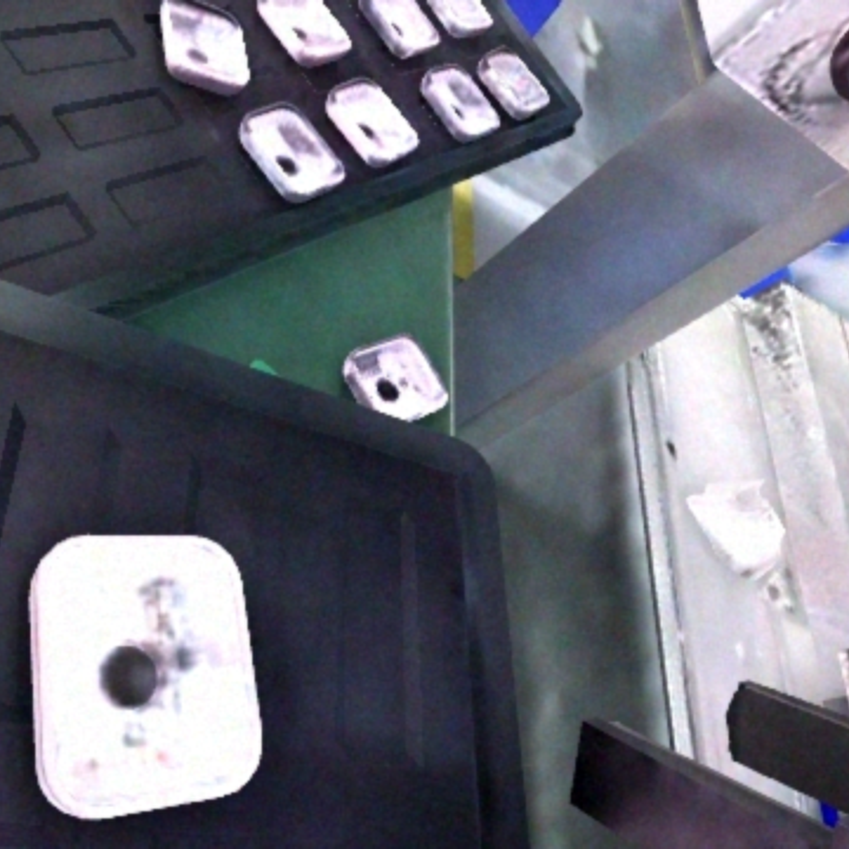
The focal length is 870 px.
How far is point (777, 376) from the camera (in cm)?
50.8
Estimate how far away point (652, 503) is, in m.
0.41
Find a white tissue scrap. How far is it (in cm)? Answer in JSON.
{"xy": [725, 512], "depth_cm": 42.0}
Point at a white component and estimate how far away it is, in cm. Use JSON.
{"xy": [109, 611], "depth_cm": 14.8}
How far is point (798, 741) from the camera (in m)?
0.17
